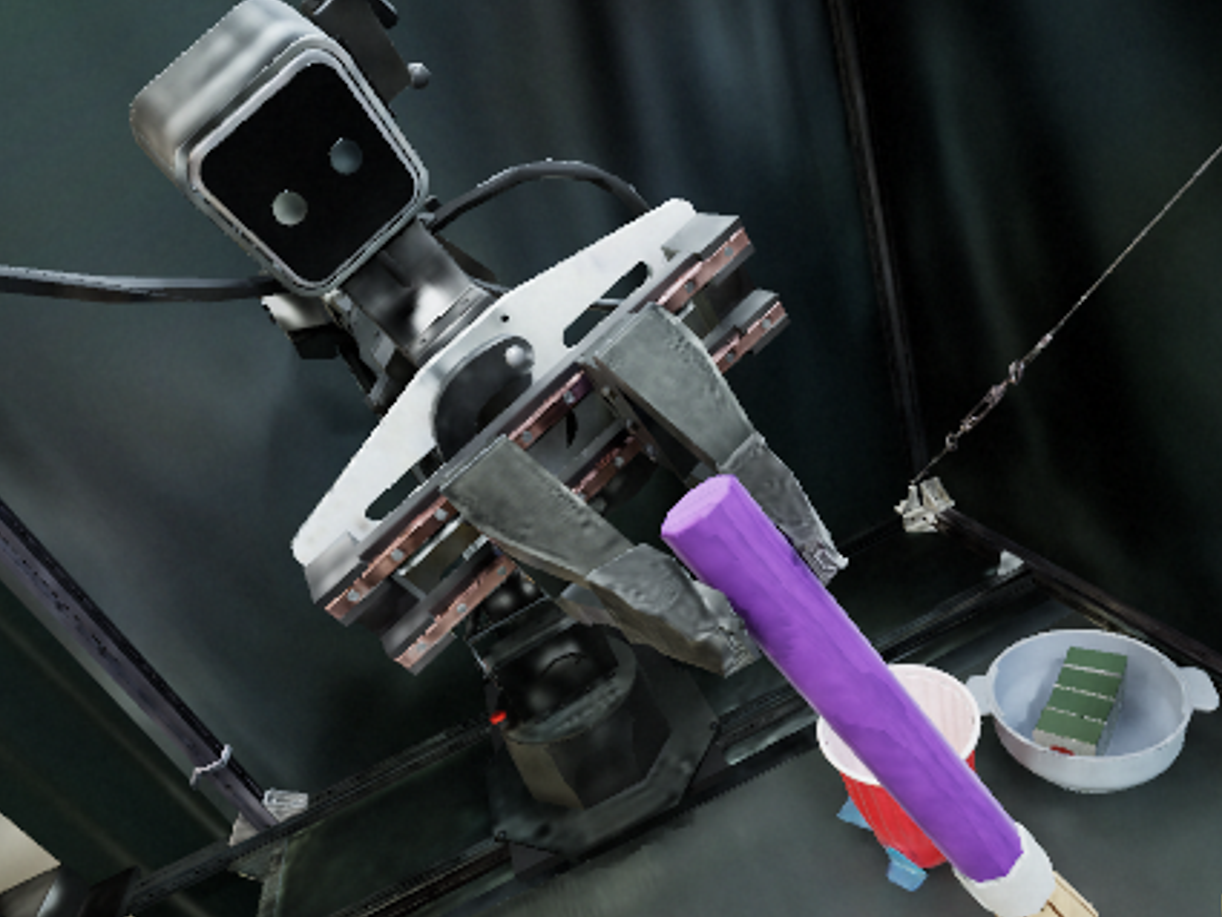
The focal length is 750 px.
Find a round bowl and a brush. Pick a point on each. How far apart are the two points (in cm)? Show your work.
Round bowl: pixel (1165, 722), depth ≈ 51.0 cm
Brush: pixel (907, 754), depth ≈ 15.1 cm
Gap across the image ≈ 28.9 cm
Depth gap = 51.0 − 15.1 = 35.9 cm
Straight-line distance = √(gap across the image² + depth gap²) = √(28.9² + 35.9²) = 46.1 cm
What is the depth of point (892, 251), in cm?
68.0
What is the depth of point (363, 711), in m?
0.724
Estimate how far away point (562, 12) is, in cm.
53.7
